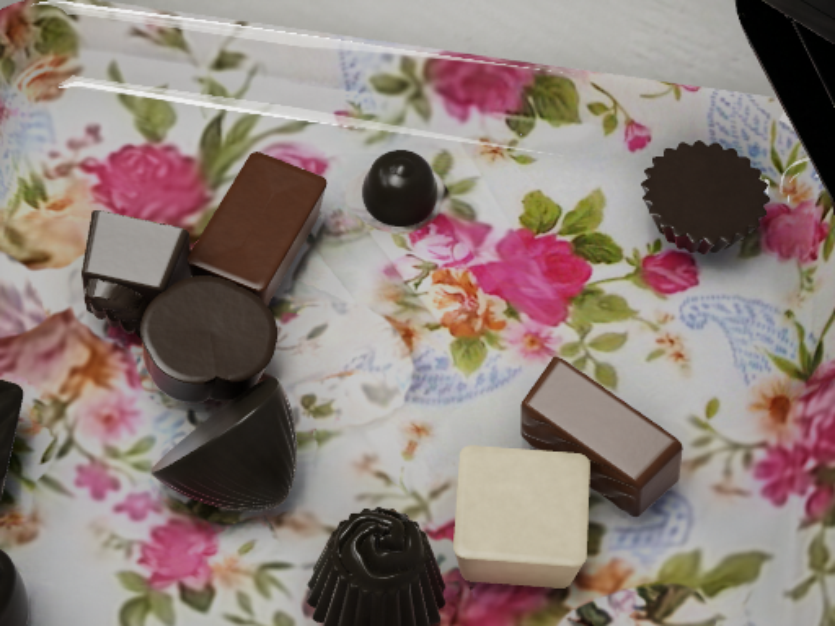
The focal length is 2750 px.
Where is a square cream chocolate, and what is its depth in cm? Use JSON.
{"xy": [511, 502], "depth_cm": 57.3}
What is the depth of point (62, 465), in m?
0.59
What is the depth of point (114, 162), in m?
0.64
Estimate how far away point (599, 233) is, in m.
0.63
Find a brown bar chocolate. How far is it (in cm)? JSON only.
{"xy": [638, 462], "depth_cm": 57.7}
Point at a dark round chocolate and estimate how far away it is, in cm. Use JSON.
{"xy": [410, 586], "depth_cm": 55.8}
